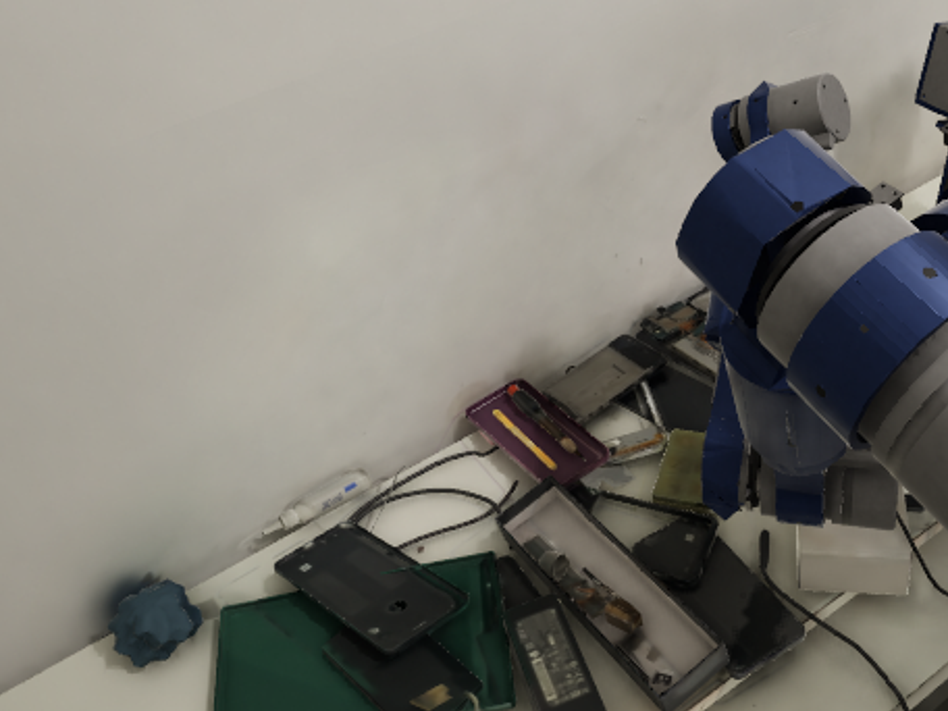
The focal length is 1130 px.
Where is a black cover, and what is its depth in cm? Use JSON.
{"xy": [358, 591], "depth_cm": 97.4}
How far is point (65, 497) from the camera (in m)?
0.93
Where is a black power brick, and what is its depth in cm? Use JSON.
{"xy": [554, 689], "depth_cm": 86.6}
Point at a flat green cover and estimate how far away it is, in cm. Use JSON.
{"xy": [256, 699], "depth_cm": 90.9}
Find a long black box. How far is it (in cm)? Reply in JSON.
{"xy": [545, 512], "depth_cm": 103.5}
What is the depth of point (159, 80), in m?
0.82
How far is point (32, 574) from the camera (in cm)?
93.7
